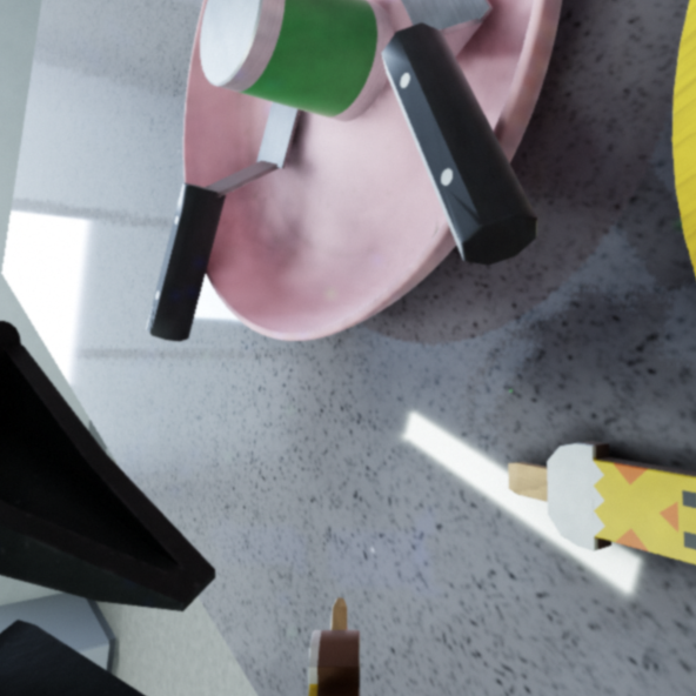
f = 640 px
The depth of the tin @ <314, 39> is eight inches.
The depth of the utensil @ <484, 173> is six inches.
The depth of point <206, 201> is eleven inches.
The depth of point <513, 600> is eight inches.
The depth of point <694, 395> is six inches.
